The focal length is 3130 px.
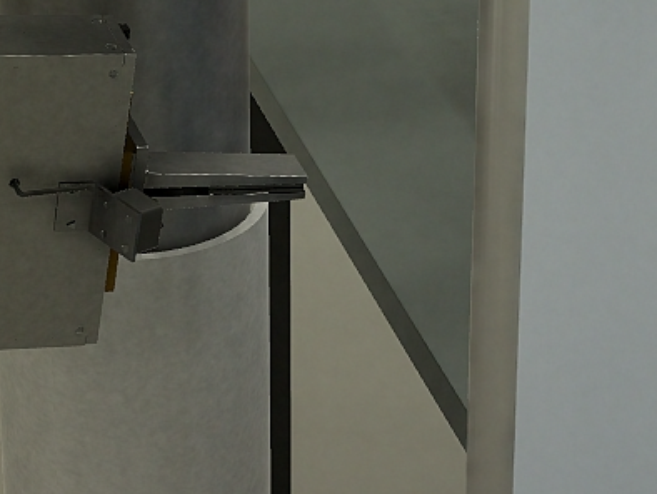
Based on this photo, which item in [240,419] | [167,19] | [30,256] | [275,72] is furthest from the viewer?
[275,72]

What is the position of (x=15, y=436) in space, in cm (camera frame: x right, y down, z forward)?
(-18.0, 10.9, 179.7)

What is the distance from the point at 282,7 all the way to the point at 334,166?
0.965 feet

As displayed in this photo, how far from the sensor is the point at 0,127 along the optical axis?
149.4 cm

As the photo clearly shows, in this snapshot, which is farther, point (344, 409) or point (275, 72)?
point (344, 409)

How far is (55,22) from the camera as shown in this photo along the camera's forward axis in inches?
59.62

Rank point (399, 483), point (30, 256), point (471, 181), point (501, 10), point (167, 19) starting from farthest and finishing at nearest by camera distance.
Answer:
1. point (399, 483)
2. point (471, 181)
3. point (167, 19)
4. point (30, 256)
5. point (501, 10)

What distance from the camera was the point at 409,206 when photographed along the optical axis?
6.848 feet

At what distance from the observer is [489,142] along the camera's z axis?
1347 mm

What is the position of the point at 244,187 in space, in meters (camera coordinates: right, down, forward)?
(-0.042, -0.030, 1.571)

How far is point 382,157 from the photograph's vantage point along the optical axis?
215.7 cm

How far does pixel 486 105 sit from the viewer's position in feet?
4.397

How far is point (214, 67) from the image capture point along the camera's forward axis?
5.556ft

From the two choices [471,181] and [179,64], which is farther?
[471,181]

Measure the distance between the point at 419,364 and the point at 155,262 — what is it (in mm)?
274

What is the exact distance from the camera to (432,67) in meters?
2.301

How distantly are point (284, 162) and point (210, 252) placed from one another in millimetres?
151

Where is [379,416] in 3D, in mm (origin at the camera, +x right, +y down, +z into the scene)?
(55, 182, 3363)

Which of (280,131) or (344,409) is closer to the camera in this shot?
(280,131)

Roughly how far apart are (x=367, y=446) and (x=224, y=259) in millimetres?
1587

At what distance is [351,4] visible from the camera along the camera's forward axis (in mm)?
2413

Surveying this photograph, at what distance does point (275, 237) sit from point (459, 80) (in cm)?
32.8

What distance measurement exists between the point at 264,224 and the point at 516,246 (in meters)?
0.413
